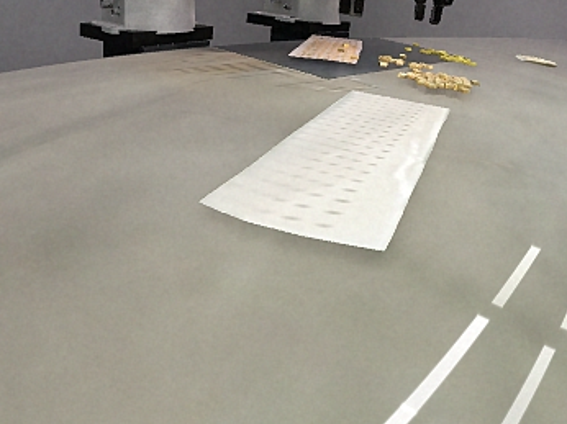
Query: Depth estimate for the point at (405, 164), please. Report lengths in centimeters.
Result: 29.4
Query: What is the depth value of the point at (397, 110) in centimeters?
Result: 41.4
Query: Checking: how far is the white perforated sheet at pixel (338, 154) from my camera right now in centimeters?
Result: 30.2
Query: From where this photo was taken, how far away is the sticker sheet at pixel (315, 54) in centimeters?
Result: 66.3
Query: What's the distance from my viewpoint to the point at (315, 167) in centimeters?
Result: 28.0
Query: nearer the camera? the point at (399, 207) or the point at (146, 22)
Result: point at (399, 207)
